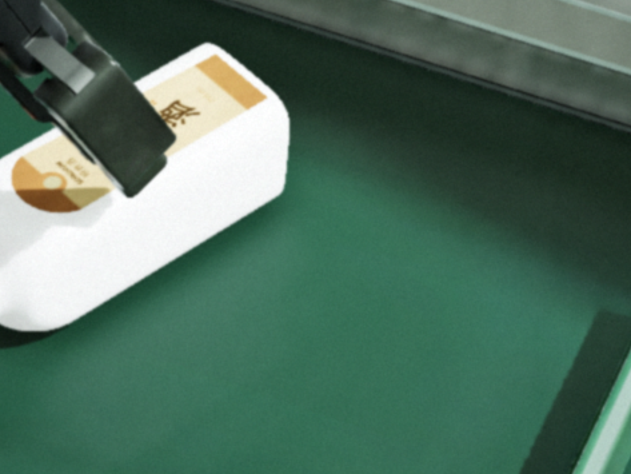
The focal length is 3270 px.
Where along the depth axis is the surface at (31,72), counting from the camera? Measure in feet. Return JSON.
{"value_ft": 3.8}
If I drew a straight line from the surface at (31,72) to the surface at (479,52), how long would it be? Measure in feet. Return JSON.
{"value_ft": 0.9}
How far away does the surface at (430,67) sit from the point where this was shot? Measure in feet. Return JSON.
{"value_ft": 4.6}
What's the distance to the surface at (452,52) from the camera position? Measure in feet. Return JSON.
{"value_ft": 4.5}
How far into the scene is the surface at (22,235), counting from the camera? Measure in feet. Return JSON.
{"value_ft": 4.0}
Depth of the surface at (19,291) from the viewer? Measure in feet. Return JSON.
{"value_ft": 4.1}
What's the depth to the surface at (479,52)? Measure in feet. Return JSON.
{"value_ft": 4.5}
